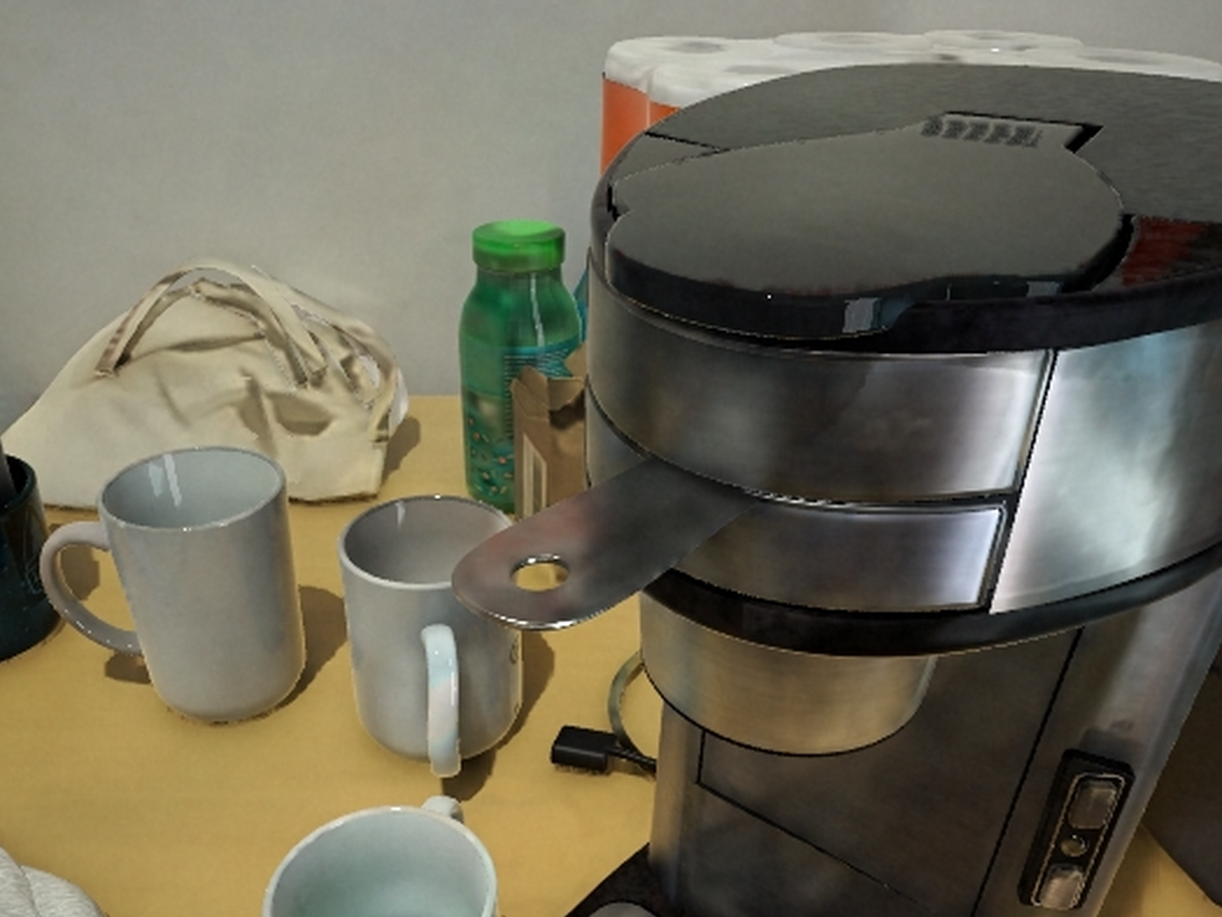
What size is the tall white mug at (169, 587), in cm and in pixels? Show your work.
True size ≈ 13.7 cm
Edge pixels: (154, 453), (185, 716)
Size in the image = √((185 − 154)² + (716 − 453)²) = 265 px
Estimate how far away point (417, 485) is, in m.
0.754
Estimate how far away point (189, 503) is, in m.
0.537
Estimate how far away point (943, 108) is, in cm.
25.3
